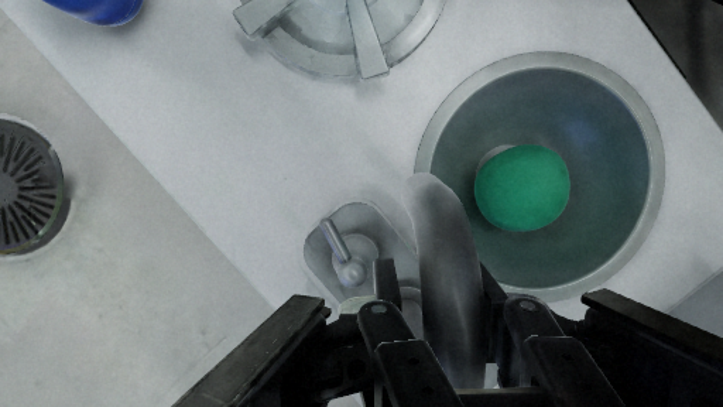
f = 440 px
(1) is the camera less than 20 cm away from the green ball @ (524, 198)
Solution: no
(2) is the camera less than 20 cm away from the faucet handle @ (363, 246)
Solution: no
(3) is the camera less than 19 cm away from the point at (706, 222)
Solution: no
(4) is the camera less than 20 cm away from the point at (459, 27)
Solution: no
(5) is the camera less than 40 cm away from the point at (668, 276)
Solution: yes
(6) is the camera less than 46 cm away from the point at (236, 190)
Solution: yes
